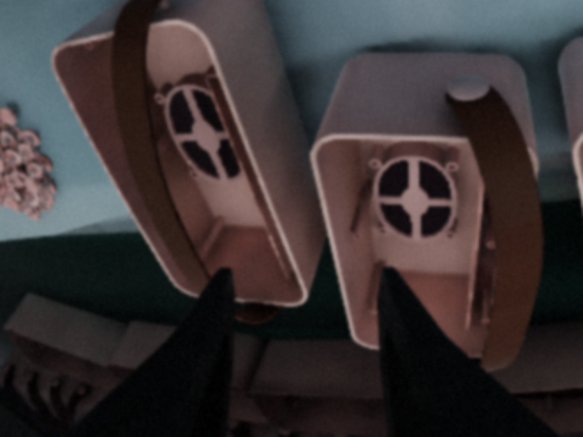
From the camera's point of view, is the brown strap @ <159, 196> or the surface at <305, 307> farther away?
The surface at <305, 307>
What's the camera's distance to the surface at <374, 43>? Roughly is fine.
23 cm
What's the distance from my viewpoint to the surface at <22, 189>? Roughly is fine.
40 cm
What distance is the surface at <316, 245> from the camera at? Roughly is fine.
29 cm
